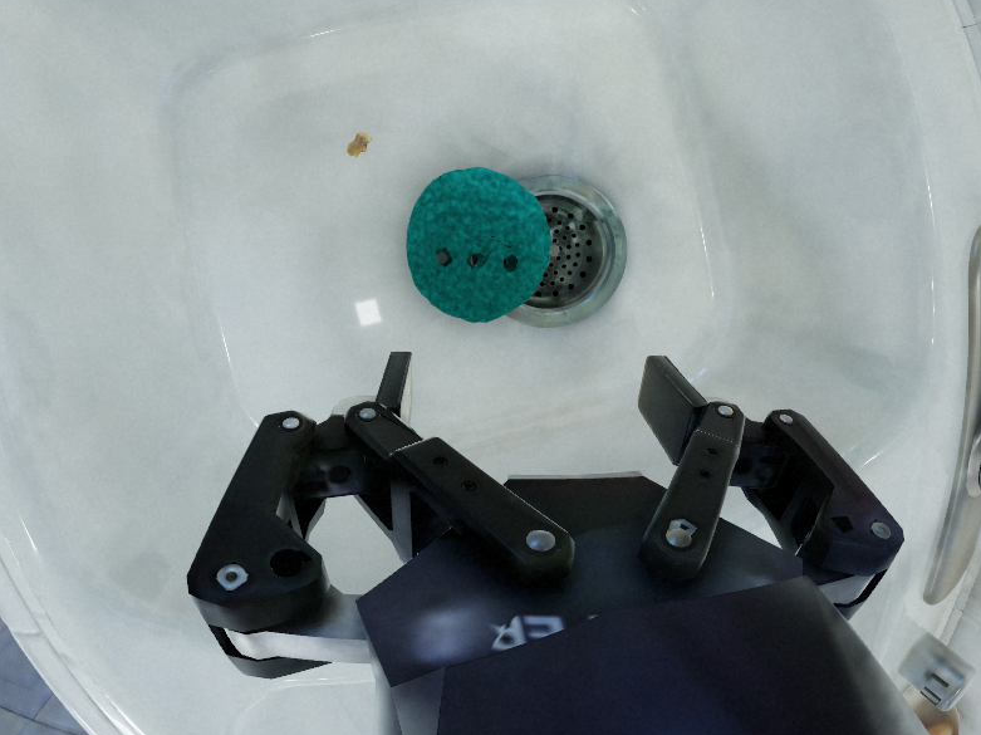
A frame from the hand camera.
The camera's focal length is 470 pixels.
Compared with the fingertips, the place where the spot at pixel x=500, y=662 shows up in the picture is lower.
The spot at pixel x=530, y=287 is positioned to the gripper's right.
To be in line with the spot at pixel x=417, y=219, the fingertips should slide 48 millimeters left.
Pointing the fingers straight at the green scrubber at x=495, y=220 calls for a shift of 0 millimeters left and 33 millimeters up.
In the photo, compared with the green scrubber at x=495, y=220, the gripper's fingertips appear lower.
